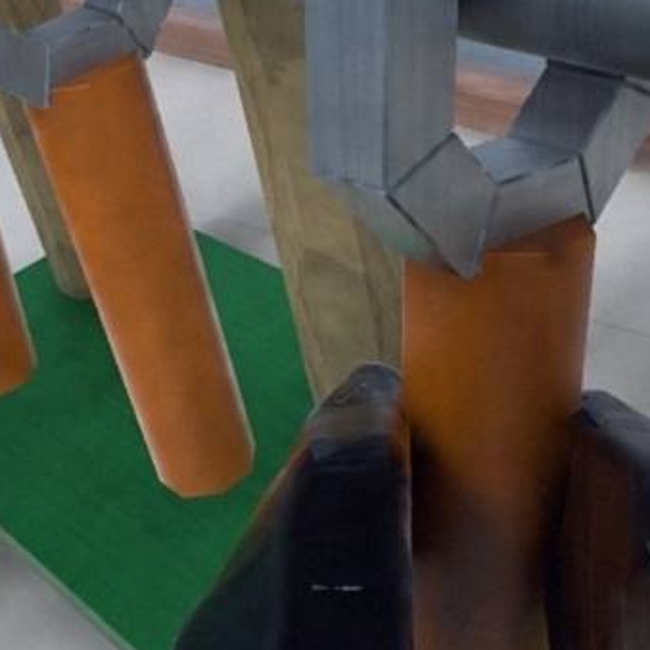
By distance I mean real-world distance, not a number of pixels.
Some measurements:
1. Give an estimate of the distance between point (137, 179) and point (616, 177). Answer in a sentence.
The real-world distance between point (137, 179) and point (616, 177) is approximately 7.1 centimeters.
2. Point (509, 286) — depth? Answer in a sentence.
In camera coordinates, point (509, 286) has a depth of 8.7 centimeters.
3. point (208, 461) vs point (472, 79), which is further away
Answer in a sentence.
Between point (208, 461) and point (472, 79), the object deeper in the scene is point (472, 79).
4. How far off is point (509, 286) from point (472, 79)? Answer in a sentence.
Measured point to point, point (472, 79) and point (509, 286) are 31.3 centimeters apart.
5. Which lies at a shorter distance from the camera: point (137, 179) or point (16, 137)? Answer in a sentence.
For point (137, 179) versus point (16, 137), closer to the camera is point (137, 179).
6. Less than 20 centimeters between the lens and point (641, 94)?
yes
